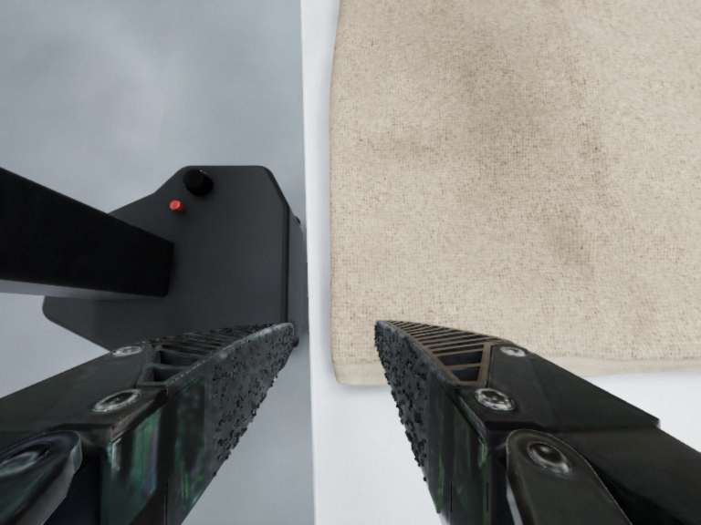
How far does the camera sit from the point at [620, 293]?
around 146 millimetres
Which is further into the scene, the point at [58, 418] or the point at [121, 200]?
the point at [121, 200]
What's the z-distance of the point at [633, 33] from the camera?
around 181 millimetres
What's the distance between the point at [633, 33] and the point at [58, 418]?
around 349 millimetres
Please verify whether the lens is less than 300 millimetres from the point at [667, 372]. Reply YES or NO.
YES
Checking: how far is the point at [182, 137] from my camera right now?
around 1083 millimetres
